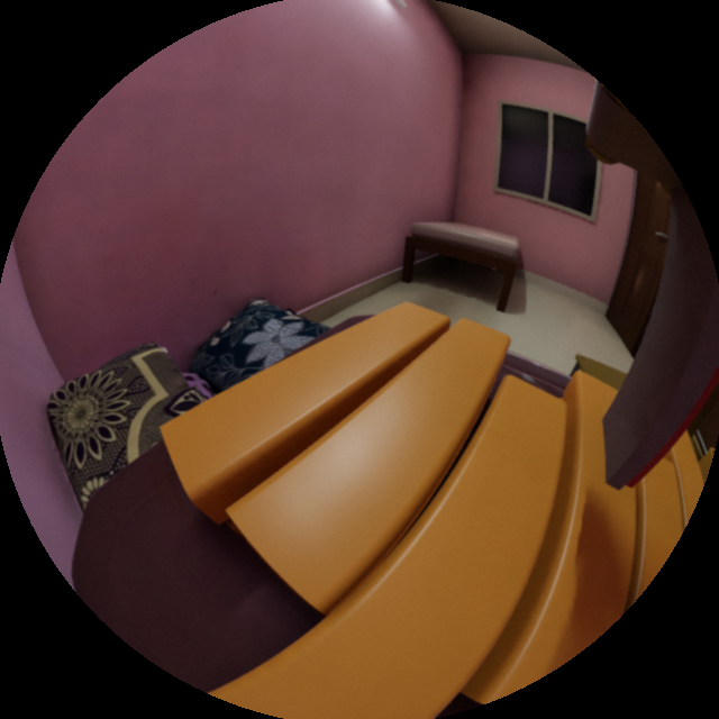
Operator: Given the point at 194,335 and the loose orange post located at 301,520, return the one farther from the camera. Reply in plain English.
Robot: Looking at the point at 194,335 and the loose orange post located at 301,520, the one further back is the point at 194,335.
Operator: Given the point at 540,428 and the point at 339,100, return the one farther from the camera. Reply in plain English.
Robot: Looking at the point at 540,428 and the point at 339,100, the one further back is the point at 339,100.
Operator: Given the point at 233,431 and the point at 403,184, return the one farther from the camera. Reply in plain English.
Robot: Looking at the point at 233,431 and the point at 403,184, the one further back is the point at 403,184.
